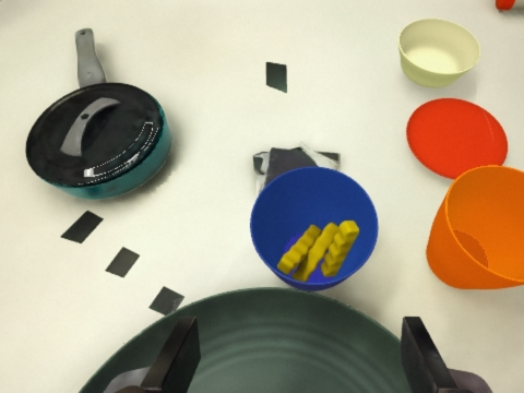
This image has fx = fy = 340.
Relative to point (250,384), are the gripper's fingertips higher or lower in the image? higher
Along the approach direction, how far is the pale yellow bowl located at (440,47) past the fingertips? 274 millimeters
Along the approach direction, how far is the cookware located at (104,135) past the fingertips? 152 millimeters
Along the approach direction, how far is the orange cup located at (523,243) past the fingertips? 92 millimeters
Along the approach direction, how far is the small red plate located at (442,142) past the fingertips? 193 millimeters
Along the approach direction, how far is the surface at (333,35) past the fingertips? 304 millimeters
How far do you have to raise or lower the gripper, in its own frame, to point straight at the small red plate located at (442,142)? up: 59 millimeters
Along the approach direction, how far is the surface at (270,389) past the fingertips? 48 millimeters
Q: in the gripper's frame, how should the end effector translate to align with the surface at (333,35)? right: 34 millimeters, up: 172 millimeters
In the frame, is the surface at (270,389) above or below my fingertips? below
